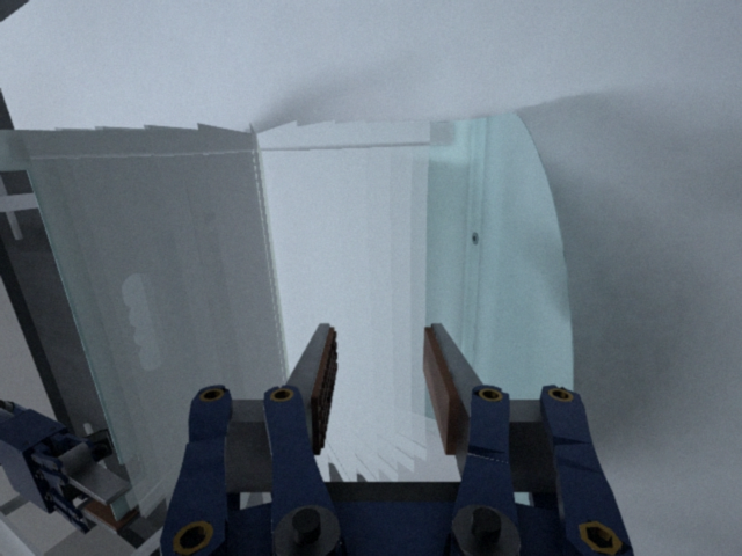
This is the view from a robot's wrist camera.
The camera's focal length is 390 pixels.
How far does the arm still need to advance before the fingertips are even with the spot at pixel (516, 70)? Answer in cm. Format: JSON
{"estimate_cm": 18.2}
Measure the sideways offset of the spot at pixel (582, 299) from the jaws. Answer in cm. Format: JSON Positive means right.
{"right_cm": 17.5}
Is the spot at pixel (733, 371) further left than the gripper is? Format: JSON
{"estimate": false}
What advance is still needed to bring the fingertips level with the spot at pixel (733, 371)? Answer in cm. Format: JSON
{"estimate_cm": 11.0}
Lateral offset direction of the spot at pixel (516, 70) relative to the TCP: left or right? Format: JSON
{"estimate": "right"}
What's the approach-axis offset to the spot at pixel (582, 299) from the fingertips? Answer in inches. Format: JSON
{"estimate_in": 6.3}
